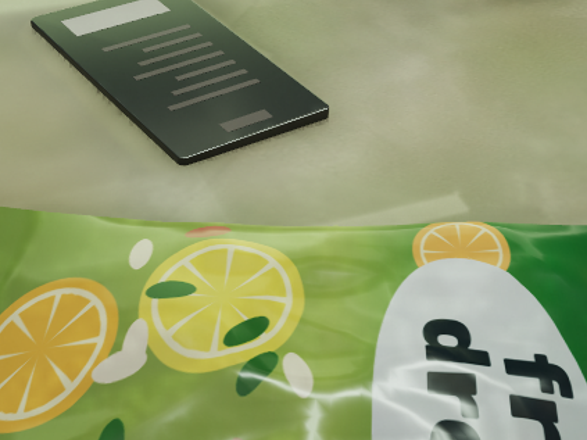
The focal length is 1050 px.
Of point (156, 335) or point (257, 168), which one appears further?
point (257, 168)

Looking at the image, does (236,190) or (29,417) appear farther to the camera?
(236,190)

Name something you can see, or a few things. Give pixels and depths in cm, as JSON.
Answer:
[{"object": "thin dark grey slab", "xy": [204, 79], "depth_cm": 28.9}]

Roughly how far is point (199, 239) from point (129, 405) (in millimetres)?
46

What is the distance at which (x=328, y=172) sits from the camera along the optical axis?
0.264m

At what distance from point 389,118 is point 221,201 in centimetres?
5.9

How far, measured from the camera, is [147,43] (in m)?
0.302

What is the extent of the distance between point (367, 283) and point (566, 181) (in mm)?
84

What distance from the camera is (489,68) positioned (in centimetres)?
30.8

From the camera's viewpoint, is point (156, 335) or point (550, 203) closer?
point (156, 335)

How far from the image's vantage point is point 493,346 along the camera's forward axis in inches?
7.63

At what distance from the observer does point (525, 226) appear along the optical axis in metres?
0.232

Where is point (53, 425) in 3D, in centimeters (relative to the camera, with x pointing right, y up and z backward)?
(-4.1, -3.5, -18.2)

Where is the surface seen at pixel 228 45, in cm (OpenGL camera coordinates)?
(-1.9, 5.0, -30.3)

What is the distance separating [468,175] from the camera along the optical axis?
26.7 cm

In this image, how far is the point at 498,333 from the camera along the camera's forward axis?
0.197m

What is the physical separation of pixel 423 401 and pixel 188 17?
0.171 metres

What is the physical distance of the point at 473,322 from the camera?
198 millimetres
